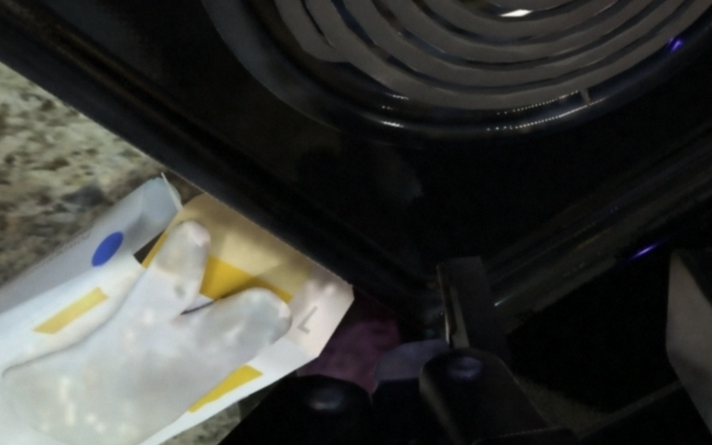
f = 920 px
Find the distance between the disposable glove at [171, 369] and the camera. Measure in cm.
45.0 centimeters
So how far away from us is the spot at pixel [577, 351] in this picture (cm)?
44.1 centimeters
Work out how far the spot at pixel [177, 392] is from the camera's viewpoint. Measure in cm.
45.9 centimeters
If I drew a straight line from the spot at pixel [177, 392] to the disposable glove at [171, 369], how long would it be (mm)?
16 millimeters
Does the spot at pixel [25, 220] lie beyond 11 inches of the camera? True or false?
true
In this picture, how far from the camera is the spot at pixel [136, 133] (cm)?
34.5 centimeters
